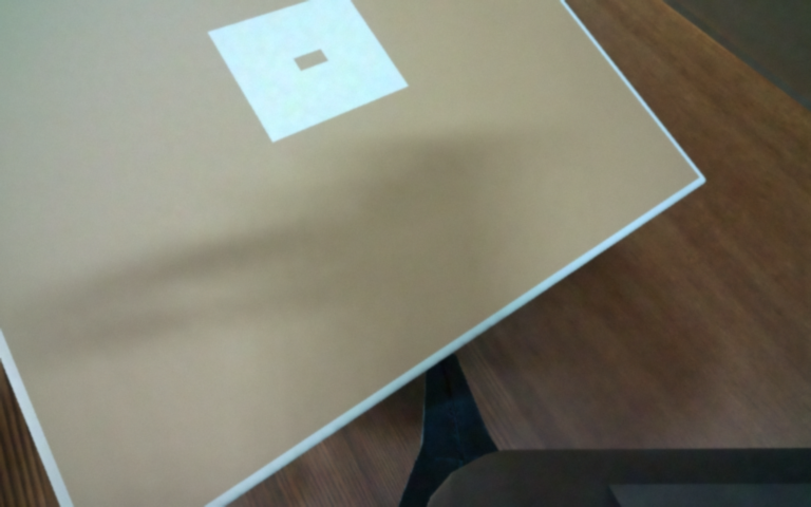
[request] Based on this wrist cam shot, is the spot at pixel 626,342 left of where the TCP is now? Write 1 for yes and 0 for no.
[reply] 0
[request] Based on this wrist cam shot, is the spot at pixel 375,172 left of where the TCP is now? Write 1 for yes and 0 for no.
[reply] 1
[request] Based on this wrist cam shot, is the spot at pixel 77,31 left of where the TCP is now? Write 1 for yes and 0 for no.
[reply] 1
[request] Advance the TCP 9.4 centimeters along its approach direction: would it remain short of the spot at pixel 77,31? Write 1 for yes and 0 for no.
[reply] 0
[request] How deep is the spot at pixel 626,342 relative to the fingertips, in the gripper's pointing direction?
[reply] 6 centimeters
